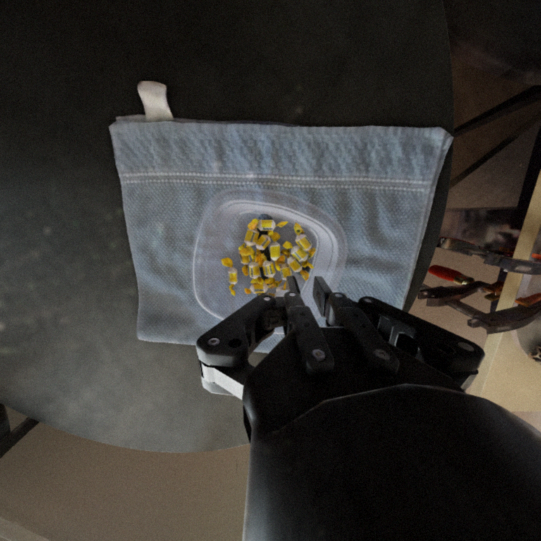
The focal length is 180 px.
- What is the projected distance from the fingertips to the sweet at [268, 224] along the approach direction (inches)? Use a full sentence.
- Along the tool axis, the sweet at [268, 224] sits beyond the tool tip by 3.3 in.
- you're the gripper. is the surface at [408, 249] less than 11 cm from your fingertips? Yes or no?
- no
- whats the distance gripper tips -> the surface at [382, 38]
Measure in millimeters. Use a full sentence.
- Right now, the surface at [382, 38] is 275 mm from the gripper tips.
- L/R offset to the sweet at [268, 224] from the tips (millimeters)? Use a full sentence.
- To be in line with the sweet at [268, 224], the fingertips should slide 34 mm to the left.
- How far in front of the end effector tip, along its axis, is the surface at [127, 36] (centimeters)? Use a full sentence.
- Measured along the approach axis, the fingertips are short of the surface at [127, 36] by 12.9 cm.
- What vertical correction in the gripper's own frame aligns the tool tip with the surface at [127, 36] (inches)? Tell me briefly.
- You'd move 9.9 in up.
